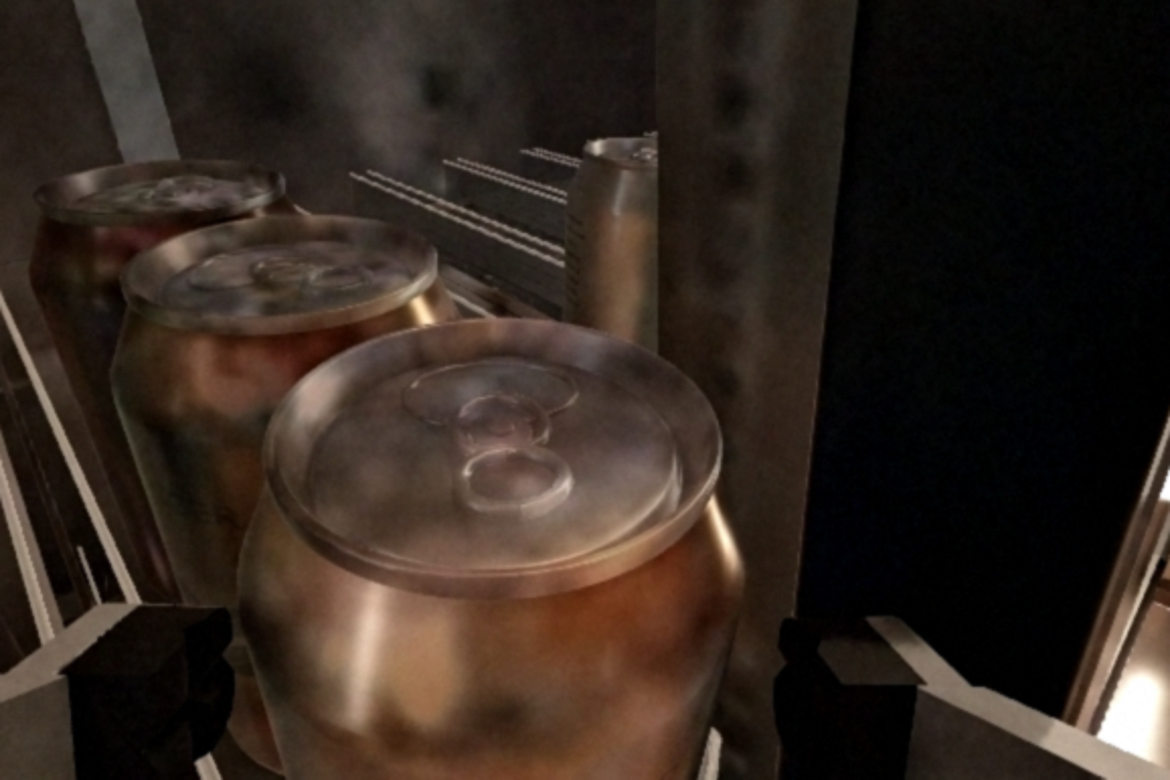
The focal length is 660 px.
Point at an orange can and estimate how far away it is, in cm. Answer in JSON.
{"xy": [381, 606], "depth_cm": 6.1}
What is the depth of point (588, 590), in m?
0.062
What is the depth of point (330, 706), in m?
0.064
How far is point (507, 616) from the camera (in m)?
0.060
